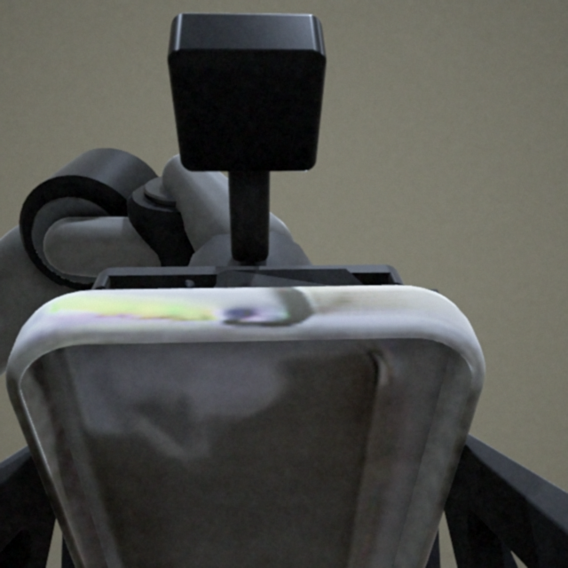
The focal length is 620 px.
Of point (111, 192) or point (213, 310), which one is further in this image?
point (111, 192)

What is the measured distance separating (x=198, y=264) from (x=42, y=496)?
0.451ft

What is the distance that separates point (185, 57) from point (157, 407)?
0.309 feet

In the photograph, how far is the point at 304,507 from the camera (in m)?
0.129

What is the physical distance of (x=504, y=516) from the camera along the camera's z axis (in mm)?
89

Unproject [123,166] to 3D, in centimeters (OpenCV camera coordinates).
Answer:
(-8.3, -6.1, 32.0)

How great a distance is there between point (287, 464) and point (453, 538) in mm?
33

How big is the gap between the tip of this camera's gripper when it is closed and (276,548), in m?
0.037

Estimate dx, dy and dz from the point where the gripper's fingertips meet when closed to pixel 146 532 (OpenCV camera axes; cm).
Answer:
(-2.3, 2.0, 1.8)

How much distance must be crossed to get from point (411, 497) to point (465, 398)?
40mm

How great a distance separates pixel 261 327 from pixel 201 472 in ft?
0.158

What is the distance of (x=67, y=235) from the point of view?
0.933 feet

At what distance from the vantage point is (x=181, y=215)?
0.885 feet

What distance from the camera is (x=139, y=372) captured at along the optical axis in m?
0.101

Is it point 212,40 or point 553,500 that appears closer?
point 553,500

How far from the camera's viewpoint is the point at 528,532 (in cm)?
8.2

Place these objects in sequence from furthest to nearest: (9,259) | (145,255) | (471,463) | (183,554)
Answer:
(9,259) → (145,255) → (183,554) → (471,463)

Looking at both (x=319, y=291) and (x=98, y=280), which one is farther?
(x=98, y=280)

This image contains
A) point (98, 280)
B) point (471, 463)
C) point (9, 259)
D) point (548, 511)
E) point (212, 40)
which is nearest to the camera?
point (548, 511)

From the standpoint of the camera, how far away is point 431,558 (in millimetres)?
132

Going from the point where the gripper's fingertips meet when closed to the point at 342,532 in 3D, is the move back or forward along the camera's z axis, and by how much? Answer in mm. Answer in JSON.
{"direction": "forward", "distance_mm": 22}

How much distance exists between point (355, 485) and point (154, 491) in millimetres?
40

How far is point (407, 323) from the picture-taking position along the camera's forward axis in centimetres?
8.6

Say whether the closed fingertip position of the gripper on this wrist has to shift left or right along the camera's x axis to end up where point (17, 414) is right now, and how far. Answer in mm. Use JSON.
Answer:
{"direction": "left", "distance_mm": 34}

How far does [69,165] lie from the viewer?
0.312m

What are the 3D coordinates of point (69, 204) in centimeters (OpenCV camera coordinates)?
(-10.2, -3.8, 29.3)

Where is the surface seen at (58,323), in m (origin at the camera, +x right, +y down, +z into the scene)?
(-0.031, 0.005, 0.085)
